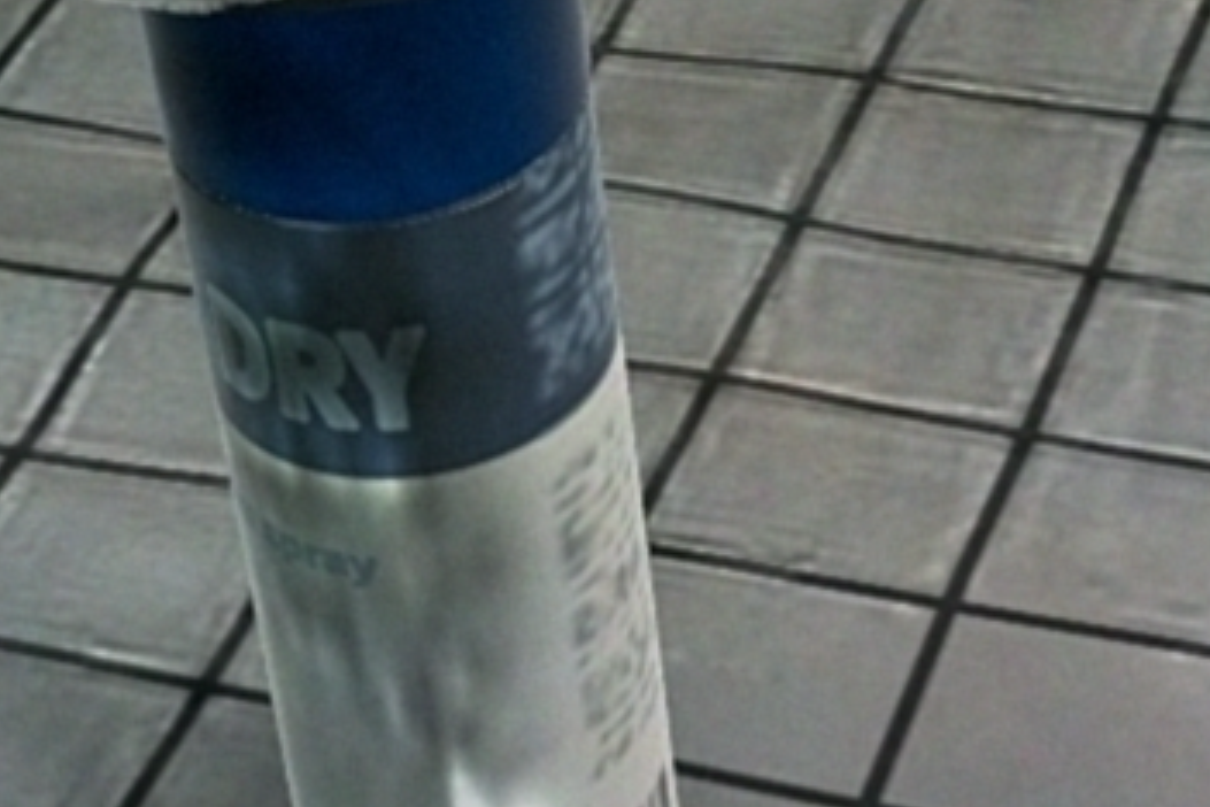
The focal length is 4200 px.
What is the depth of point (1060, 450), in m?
0.597
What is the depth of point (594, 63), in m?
0.682
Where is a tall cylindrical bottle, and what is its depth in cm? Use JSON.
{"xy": [425, 774], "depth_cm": 48.2}
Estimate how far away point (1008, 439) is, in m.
0.599
